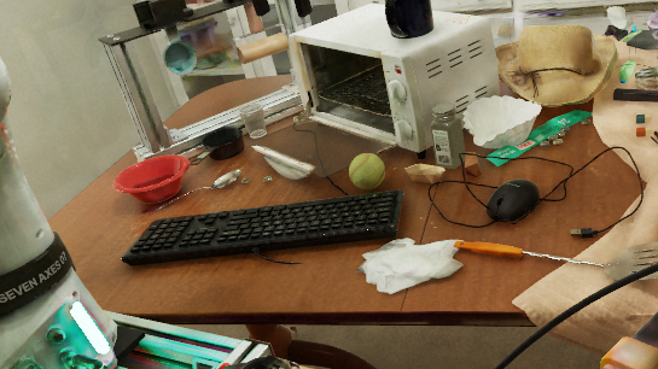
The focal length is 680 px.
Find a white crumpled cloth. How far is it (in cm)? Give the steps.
Pixel: (392, 261)
Endpoints: (366, 275), (456, 247)
Size in pixels = sqrt((456 - 366)**2 + (275 - 247)**2) = 94 px
Physical size ~ 13.9 cm
Depth = focal length * physical size / size in pixels = 680 * 13.9 / 94 = 100.6 cm
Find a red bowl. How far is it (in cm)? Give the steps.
Pixel: (167, 182)
Endpoints: (120, 191), (188, 169)
Size in pixels = sqrt((188 - 120)**2 + (191 - 169)**2) = 71 px
Physical size ~ 12.6 cm
Depth = focal length * physical size / size in pixels = 680 * 12.6 / 71 = 120.7 cm
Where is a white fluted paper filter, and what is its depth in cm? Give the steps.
Pixel: (514, 123)
Endpoints: (463, 121), (534, 121)
Size in pixels = 534 - 463 = 71 px
Physical size ~ 12.9 cm
Depth = focal length * physical size / size in pixels = 680 * 12.9 / 71 = 123.5 cm
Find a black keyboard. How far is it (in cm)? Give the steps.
Pixel: (367, 223)
Endpoints: (130, 246), (400, 213)
Size in pixels = sqrt((400 - 130)**2 + (246 - 213)**2) = 272 px
Physical size ~ 45.0 cm
Depth = focal length * physical size / size in pixels = 680 * 45.0 / 272 = 112.5 cm
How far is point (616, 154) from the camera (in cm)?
116.2
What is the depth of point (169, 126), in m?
1.655
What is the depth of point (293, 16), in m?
1.487
